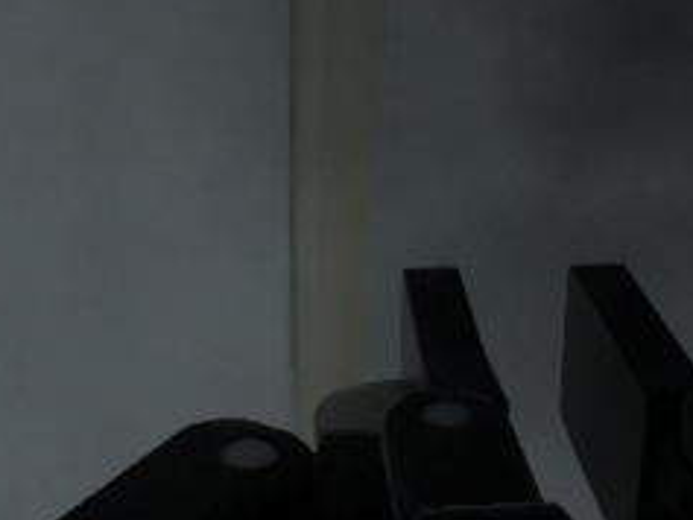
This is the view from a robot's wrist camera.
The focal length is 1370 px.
Please estimate how far the spot at (290, 150) lies from the spot at (580, 430). [inches] Number only.
2.7

Checking: how far is the spot at (668, 62) from the spot at (641, 86) in inches? Number only.
0.2

What distance separates the spot at (328, 363) from the spot at (542, 65) in inches? Number only.
2.3

How far off is the spot at (542, 65) from whoever took this picture in inches? Number only.
8.0

